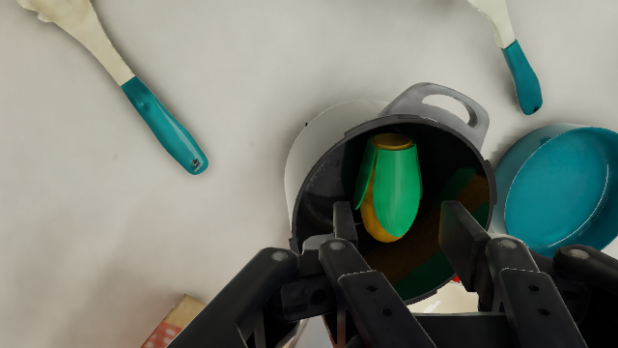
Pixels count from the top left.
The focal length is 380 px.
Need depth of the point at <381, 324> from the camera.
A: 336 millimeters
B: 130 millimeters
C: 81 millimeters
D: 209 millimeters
C
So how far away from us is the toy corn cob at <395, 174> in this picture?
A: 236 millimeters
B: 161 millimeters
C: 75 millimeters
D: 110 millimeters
A
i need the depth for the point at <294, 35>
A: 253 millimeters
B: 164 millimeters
A
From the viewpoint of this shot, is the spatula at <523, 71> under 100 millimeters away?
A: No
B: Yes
A
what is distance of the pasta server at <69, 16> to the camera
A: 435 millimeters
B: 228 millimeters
B
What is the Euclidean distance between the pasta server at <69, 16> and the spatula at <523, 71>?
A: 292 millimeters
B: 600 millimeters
A
